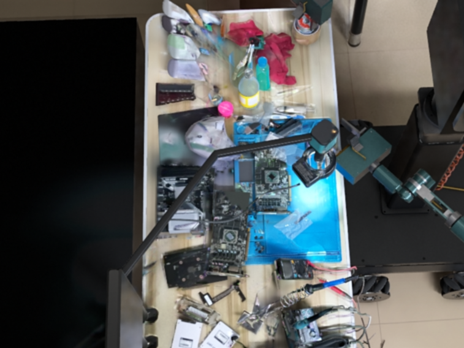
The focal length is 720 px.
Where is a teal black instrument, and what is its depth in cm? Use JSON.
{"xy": [325, 139], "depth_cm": 177.2}
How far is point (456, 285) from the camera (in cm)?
265.6
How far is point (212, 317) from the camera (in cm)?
202.7
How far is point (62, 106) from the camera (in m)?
2.270
